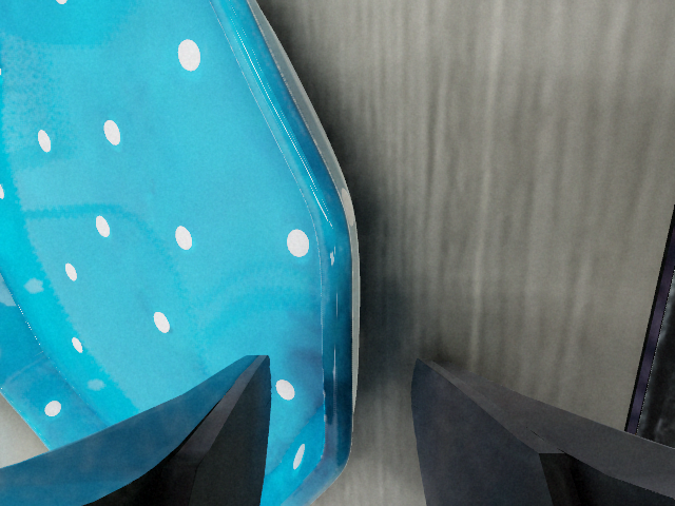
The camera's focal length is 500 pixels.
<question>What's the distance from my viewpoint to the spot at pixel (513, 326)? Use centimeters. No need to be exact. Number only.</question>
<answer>10</answer>
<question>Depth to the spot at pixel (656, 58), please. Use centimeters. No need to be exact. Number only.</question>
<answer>7</answer>
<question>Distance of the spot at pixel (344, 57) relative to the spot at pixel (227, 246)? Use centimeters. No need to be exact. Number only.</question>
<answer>5</answer>
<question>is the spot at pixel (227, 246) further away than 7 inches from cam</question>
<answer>No.</answer>
